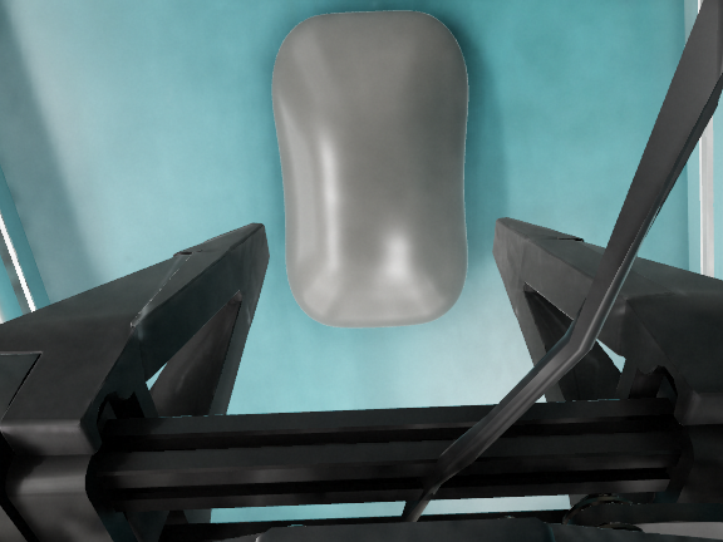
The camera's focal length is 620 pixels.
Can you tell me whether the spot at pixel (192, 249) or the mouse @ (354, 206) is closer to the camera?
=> The spot at pixel (192, 249) sits closer.
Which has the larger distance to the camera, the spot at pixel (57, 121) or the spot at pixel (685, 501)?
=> I'd go with the spot at pixel (57, 121).
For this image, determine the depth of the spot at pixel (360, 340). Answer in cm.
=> Close to 24.4 centimeters.
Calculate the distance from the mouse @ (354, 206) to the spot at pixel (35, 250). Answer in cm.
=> Around 12.9 centimeters.
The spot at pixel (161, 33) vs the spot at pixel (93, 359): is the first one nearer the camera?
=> No
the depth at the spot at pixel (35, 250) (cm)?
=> Its depth is about 23.4 centimeters.
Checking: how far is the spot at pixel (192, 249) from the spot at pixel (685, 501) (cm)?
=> Roughly 10.7 centimeters in a straight line.
